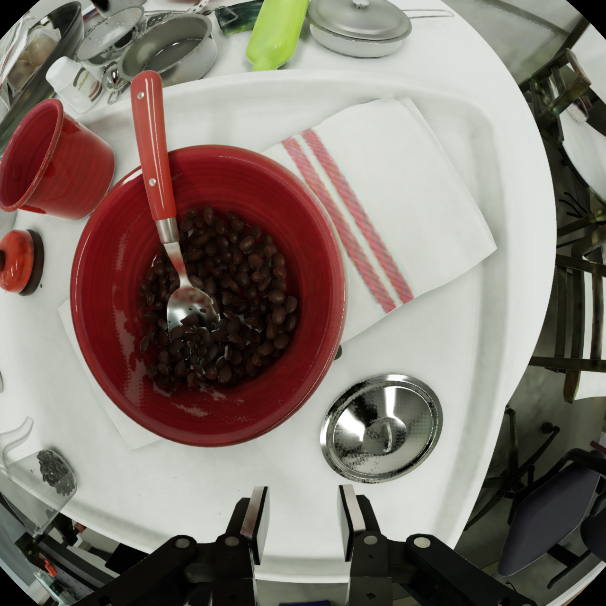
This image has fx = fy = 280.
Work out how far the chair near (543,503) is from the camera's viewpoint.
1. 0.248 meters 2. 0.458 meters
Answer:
2. 0.458 meters
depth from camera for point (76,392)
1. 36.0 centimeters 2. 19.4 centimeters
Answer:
2. 19.4 centimeters
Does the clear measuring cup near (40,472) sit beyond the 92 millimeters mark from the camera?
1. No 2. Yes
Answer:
2. Yes
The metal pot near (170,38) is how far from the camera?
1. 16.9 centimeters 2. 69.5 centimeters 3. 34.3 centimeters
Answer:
1. 16.9 centimeters
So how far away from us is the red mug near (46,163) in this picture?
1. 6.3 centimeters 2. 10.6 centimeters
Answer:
2. 10.6 centimeters
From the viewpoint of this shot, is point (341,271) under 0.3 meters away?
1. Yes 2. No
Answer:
1. Yes
